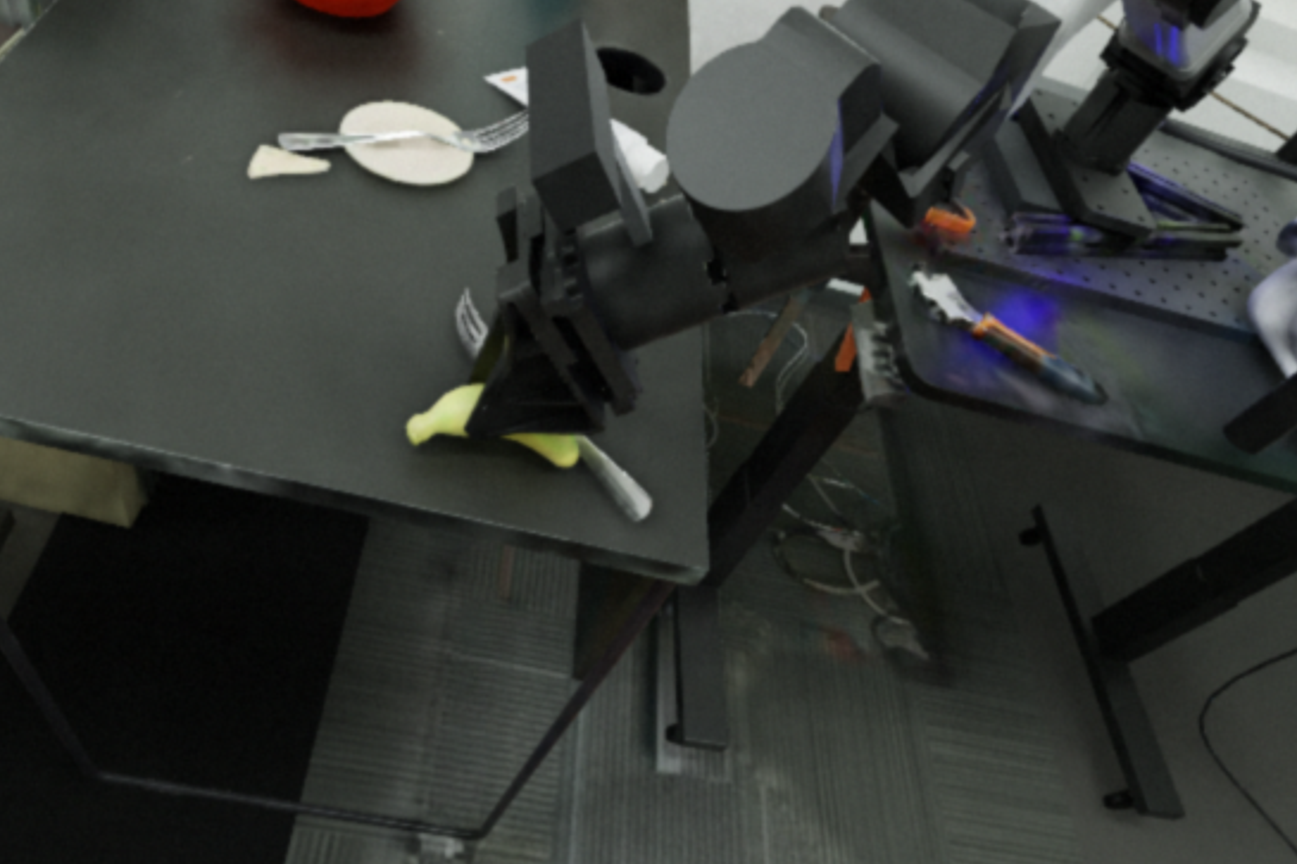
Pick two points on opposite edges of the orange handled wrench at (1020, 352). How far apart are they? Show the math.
Actual span ≈ 16.5 cm
Endpoints: (911, 276), (1097, 406)
Span in the image = sqrt((1097 - 911)^2 + (406 - 276)^2) = 227 px
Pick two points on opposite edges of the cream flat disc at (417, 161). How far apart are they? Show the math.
Actual span ≈ 8.2 cm
Endpoints: (359, 161), (471, 161)
Span in the image = 471 - 359 = 112 px
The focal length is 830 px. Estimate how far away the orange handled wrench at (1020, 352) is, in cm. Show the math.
Depth = focal length * actual span / span in the image = 830 * 16.5 / 227 = 60.3 cm
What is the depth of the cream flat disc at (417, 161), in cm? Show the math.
Depth = focal length * actual span / span in the image = 830 * 8.2 / 112 = 60.8 cm
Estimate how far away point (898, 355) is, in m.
0.607
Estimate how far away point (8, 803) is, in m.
0.967
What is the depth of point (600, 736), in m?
1.201
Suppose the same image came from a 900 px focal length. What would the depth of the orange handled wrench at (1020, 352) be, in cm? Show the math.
Depth = focal length * actual span / span in the image = 900 * 16.5 / 227 = 65.4 cm
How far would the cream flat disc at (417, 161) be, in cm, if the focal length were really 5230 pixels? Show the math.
Depth = focal length * actual span / span in the image = 5230 * 8.2 / 112 = 382.9 cm
